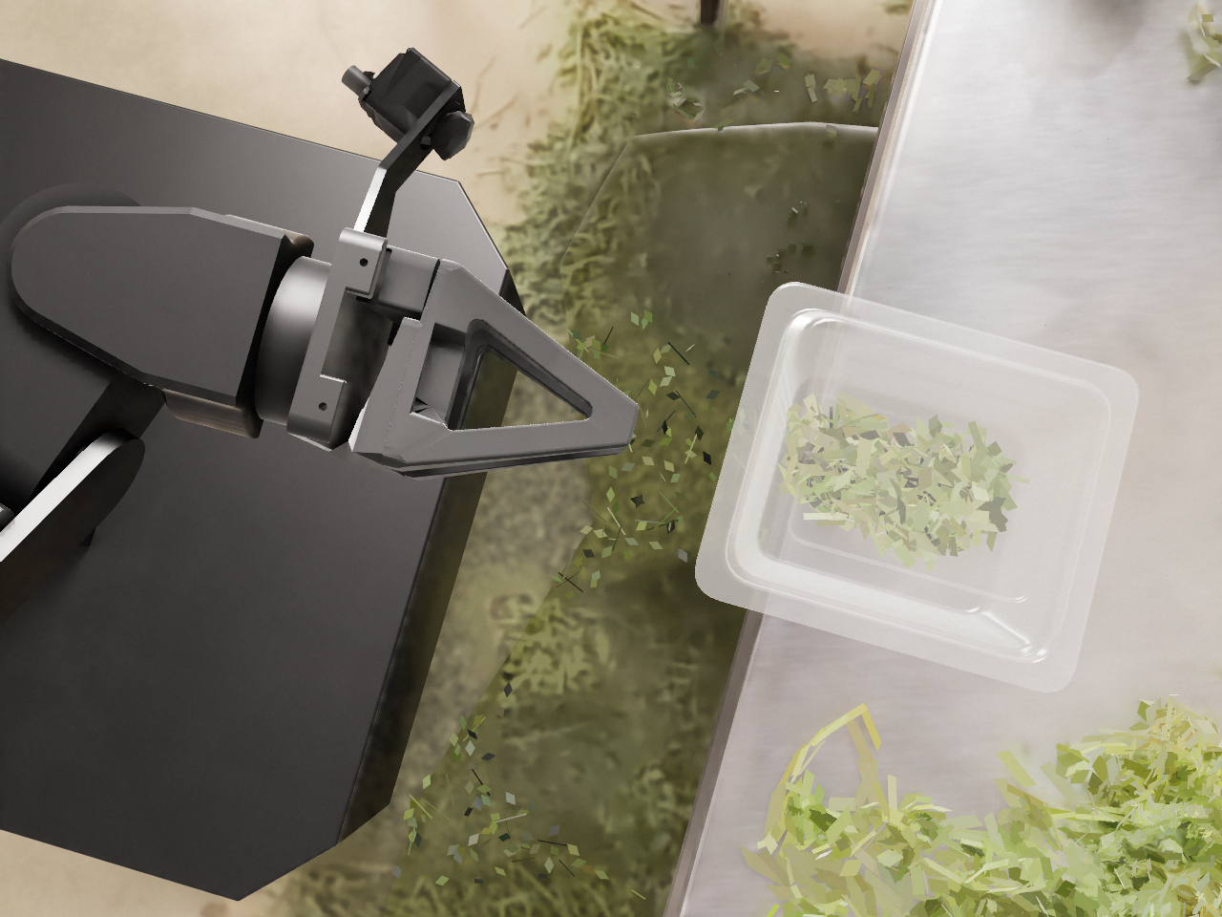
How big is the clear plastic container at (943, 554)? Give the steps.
Physical size ≈ 13.0 cm
Opposite edges: (731, 434), (1107, 537)
Size in pixels = sqrt((1107 - 731)^2 + (537 - 434)^2) = 390 px
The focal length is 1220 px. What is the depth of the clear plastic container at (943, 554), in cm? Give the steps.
Depth = focal length * physical size / size in pixels = 1220 * 13.0 / 390 = 40.7 cm
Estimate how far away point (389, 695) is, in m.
1.004
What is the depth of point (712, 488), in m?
1.161
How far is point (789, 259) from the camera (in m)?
1.158
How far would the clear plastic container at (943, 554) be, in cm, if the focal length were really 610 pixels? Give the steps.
Depth = focal length * physical size / size in pixels = 610 * 13.0 / 390 = 20.3 cm
